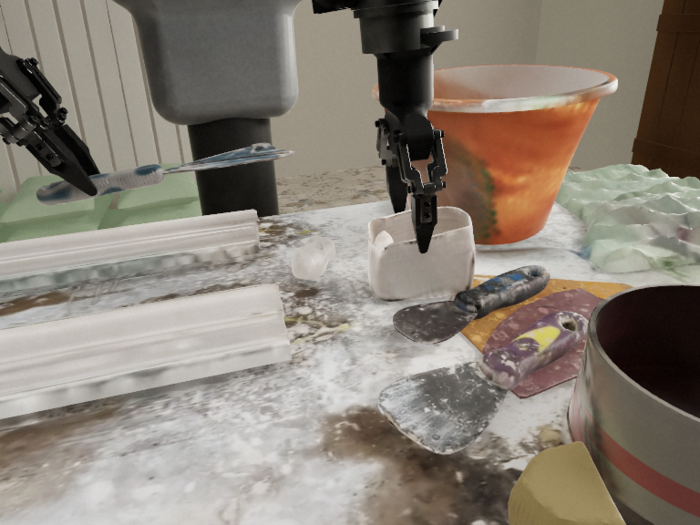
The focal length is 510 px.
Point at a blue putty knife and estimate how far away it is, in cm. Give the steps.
Position in the image: (122, 181)
Opposite edges: (36, 197), (276, 149)
Apparent span = √((276 - 36)² + (197 - 149)²) = 245 px
Real span ≈ 20.8 cm
Depth = focal length × real span / apparent span = 510 × 20.8 / 245 = 43.3 cm
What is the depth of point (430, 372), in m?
0.39
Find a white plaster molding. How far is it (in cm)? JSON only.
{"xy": [213, 326], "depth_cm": 43.8}
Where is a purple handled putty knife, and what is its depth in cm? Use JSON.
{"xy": [467, 410], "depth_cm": 36.2}
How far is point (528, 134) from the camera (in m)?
0.55
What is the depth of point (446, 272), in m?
0.52
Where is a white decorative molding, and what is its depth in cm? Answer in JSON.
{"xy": [36, 254], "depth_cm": 60.1}
